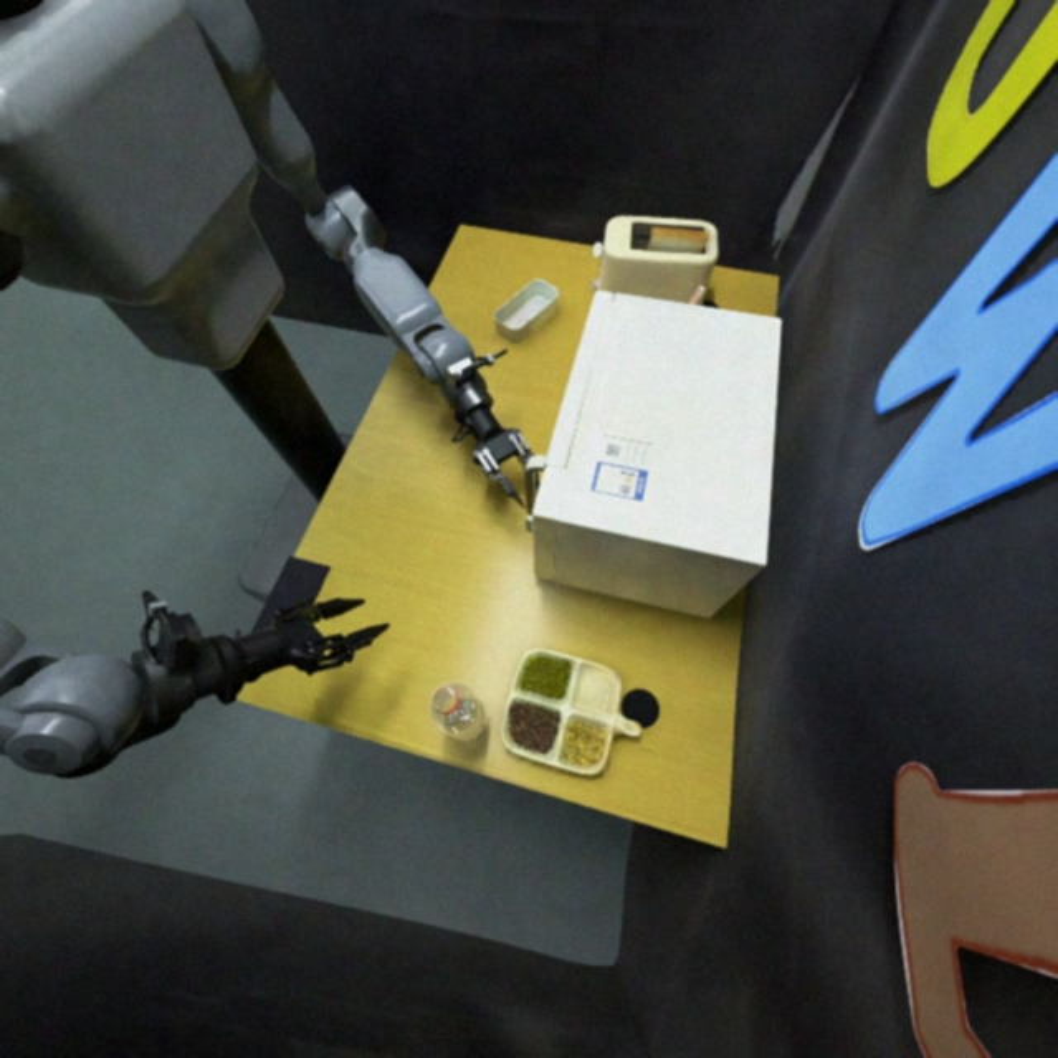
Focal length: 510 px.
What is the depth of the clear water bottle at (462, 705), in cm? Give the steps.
True size ~ 6.2 cm
Edges: (439, 728), (476, 692)
Apparent size = sqrt((476 - 439)**2 + (728 - 692)**2) = 52 px
Depth = focal length * true size / apparent size = 510 * 6.2 / 52 = 60.8 cm
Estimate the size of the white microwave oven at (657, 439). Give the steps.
True size ~ 48.1 cm
Edges: (632, 599), (679, 302)
Apparent size = sqrt((679 - 632)**2 + (599 - 302)**2) = 301 px
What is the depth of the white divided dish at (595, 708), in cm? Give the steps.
True size ~ 20.2 cm
Edges: (509, 695), (639, 732)
Apparent size = sqrt((639 - 509)**2 + (732 - 695)**2) = 135 px
Depth = focal length * true size / apparent size = 510 * 20.2 / 135 = 76.3 cm
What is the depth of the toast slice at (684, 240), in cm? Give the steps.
True size ~ 11.1 cm
Edges: (650, 238), (707, 242)
Apparent size = sqrt((707 - 650)**2 + (242 - 238)**2) = 57 px
Depth = focal length * true size / apparent size = 510 * 11.1 / 57 = 99.3 cm
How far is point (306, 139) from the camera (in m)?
0.797
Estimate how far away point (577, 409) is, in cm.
73.3
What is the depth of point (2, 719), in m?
0.410
